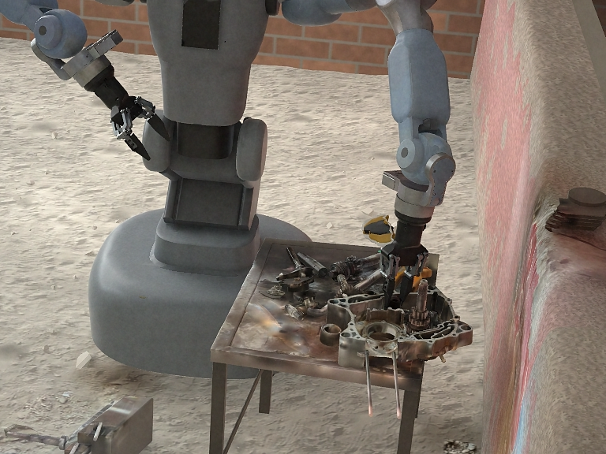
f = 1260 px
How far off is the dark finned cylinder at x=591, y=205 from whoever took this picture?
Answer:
7.5ft.
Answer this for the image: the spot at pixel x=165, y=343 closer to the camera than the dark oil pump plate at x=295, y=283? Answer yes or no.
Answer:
No.
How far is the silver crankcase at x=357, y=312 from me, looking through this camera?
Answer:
7.9ft.
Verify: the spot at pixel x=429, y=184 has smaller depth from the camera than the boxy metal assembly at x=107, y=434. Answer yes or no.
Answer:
Yes.
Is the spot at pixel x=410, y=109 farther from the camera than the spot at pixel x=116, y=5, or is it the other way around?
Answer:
The spot at pixel x=116, y=5.
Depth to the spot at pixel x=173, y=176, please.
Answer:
9.8ft.
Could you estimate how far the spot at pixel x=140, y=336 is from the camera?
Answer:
9.6ft.
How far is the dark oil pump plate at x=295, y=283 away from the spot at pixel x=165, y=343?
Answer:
1.8ft.
